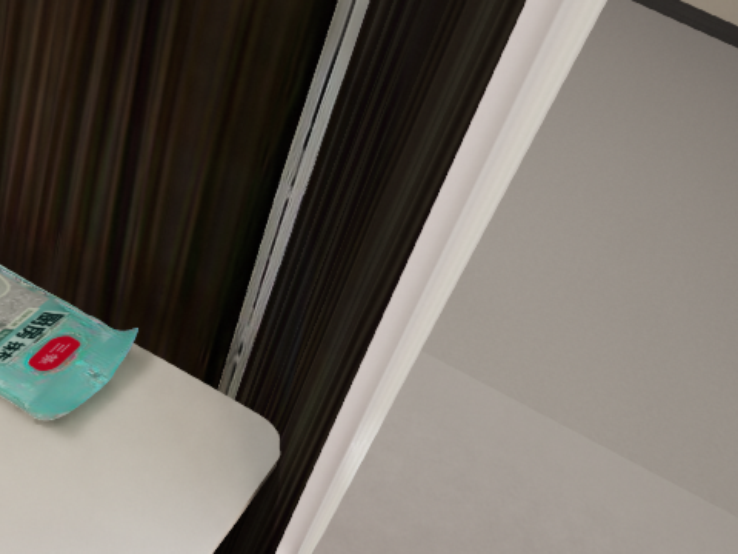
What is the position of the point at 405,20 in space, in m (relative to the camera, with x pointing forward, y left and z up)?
(1.108, -0.036, 0.254)

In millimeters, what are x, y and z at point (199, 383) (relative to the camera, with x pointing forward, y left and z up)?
(1347, 206, -130)

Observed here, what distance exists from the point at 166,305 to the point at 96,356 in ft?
1.06

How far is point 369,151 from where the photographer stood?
3.767 ft

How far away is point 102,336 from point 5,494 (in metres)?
0.25

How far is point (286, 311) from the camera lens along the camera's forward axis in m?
1.41

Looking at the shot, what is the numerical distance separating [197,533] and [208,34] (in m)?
0.59

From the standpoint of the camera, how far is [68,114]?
1447 mm

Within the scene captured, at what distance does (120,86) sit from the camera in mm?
1413

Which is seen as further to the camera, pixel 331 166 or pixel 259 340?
pixel 259 340

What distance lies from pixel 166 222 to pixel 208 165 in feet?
0.39

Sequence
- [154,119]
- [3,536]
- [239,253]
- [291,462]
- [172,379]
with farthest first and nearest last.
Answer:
[239,253]
[154,119]
[172,379]
[291,462]
[3,536]

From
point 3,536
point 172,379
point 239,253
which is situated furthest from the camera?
point 239,253

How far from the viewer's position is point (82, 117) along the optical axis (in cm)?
144.5

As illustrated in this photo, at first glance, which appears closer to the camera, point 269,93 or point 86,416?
point 86,416

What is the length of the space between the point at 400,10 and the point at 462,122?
0.827 ft

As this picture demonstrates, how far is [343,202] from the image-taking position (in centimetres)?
121.5

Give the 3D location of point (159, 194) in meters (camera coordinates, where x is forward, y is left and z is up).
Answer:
(1.504, 0.285, 0.112)

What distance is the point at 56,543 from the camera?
112.0cm

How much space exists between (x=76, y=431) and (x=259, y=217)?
16.30 inches

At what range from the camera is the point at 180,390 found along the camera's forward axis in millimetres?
1330

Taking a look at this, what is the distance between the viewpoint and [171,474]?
1.23 metres
